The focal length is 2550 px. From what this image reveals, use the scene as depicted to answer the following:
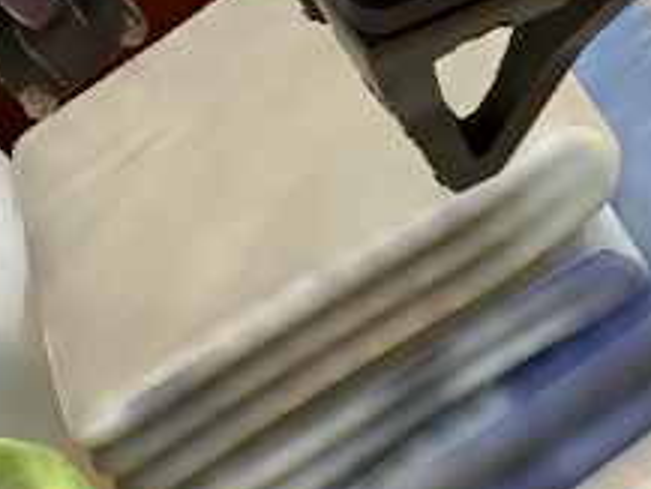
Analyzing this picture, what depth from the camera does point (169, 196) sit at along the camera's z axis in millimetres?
669

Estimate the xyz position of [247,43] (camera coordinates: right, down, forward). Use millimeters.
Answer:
(-22, -57, 726)

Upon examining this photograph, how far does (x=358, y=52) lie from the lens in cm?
40.4

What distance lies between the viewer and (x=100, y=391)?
0.599 metres

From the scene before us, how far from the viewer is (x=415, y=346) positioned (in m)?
0.601

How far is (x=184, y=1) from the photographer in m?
0.850

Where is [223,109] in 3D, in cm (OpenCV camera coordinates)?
(-2.8, -3.7, 70.0)

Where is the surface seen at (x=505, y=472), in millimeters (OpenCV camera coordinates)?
(43, 54, 601)

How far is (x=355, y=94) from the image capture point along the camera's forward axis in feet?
2.163

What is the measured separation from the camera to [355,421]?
1.961ft

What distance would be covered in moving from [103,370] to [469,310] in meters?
0.088

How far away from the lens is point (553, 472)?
23.62 inches

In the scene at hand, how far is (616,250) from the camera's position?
1.958ft
